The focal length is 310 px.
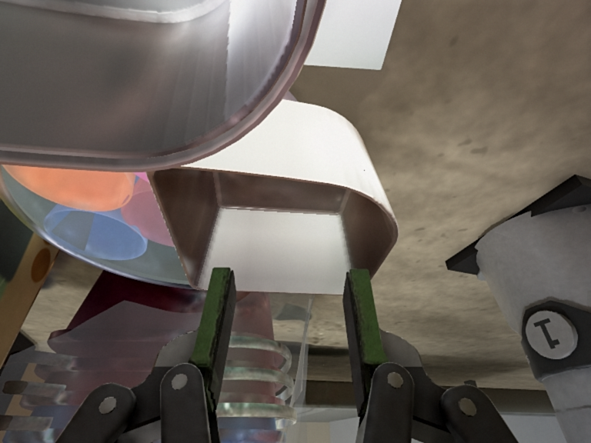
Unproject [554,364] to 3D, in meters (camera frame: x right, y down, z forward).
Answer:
(0.224, 0.124, 0.272)

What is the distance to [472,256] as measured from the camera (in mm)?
378

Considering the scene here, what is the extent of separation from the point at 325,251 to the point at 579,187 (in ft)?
0.82

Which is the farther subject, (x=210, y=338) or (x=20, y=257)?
(x=20, y=257)

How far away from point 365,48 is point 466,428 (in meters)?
0.12

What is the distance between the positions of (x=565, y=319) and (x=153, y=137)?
1.127 feet

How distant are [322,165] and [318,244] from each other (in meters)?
0.09

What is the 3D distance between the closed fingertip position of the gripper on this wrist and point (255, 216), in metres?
0.08

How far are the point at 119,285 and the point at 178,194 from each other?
23.7 cm

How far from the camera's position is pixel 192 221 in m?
0.16

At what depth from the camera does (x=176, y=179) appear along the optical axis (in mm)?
129

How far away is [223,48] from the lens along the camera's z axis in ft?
0.27

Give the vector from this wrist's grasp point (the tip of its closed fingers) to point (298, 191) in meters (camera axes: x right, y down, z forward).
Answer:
(0.004, -0.044, 0.061)

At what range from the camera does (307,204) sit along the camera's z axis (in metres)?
0.21

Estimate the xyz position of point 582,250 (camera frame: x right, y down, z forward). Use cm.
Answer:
(26.0, 2.6, 28.6)

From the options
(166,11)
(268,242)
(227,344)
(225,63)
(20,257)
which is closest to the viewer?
(225,63)

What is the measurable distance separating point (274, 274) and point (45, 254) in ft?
0.74

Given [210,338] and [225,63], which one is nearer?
[225,63]

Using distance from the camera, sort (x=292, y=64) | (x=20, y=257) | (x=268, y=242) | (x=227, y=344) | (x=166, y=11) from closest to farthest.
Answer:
1. (x=292, y=64)
2. (x=166, y=11)
3. (x=227, y=344)
4. (x=268, y=242)
5. (x=20, y=257)

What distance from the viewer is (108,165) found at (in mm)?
75

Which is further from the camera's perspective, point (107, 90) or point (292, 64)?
point (107, 90)

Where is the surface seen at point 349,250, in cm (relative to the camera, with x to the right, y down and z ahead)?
(3.4, 1.8, 19.9)

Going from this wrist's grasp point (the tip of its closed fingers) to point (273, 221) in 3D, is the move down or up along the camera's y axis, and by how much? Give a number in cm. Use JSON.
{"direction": "up", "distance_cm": 2.6}

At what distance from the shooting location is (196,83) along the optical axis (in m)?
0.08

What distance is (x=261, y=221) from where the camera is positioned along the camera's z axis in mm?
206

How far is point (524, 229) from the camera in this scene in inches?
12.48

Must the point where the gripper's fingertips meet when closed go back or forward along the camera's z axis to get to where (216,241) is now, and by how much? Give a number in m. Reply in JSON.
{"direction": "forward", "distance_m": 0.060}
